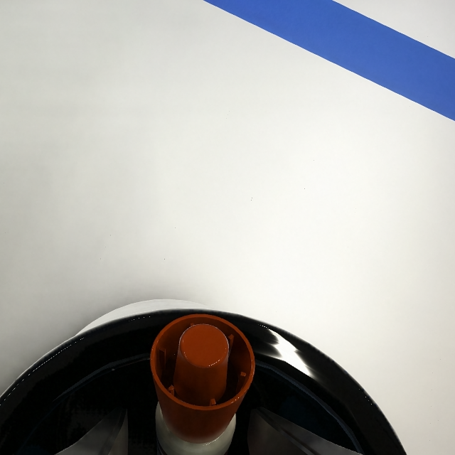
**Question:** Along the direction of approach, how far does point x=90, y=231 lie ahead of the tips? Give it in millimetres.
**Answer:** That'd be 90 millimetres.

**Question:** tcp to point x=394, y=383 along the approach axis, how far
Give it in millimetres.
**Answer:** 58 millimetres.

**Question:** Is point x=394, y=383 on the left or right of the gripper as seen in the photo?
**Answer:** Right for point x=394, y=383.

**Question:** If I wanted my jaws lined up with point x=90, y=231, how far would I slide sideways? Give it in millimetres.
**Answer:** I'd say 33 millimetres to the left.

